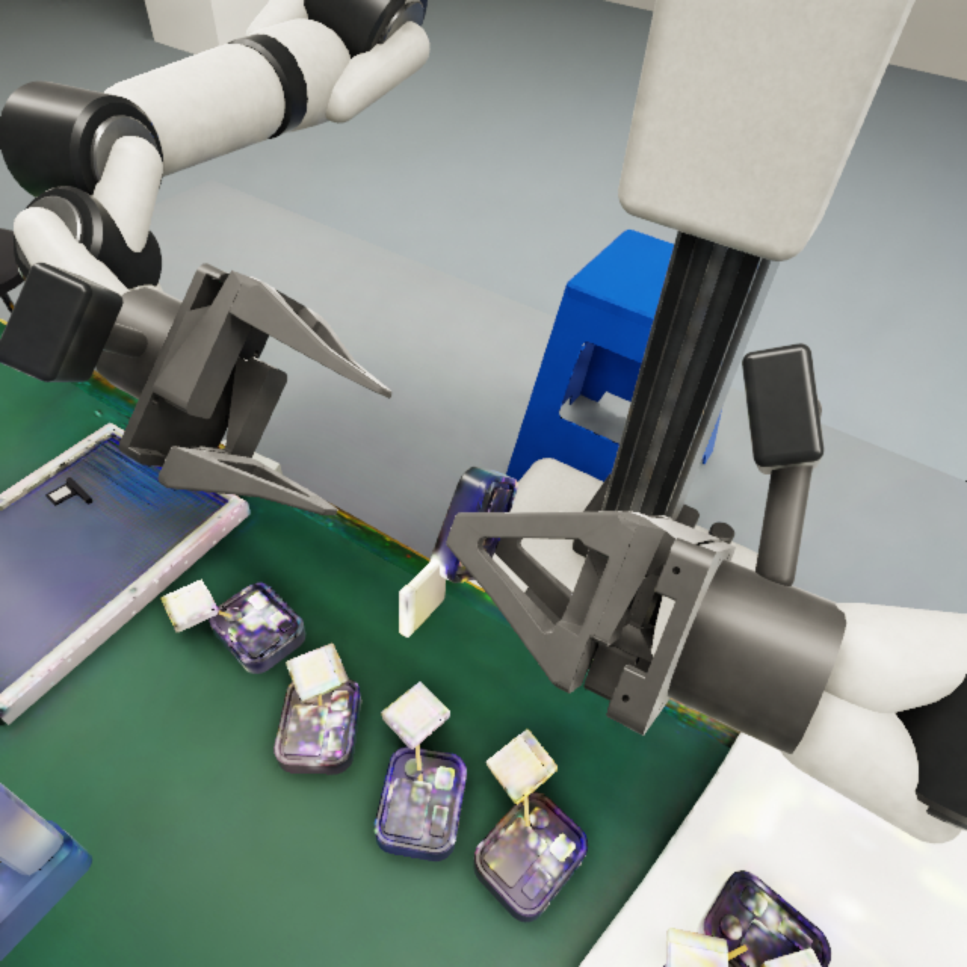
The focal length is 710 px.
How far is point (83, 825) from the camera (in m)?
0.347
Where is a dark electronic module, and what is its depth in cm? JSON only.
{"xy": [250, 620], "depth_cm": 41.8}
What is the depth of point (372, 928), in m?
0.325
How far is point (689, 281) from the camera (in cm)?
78.4
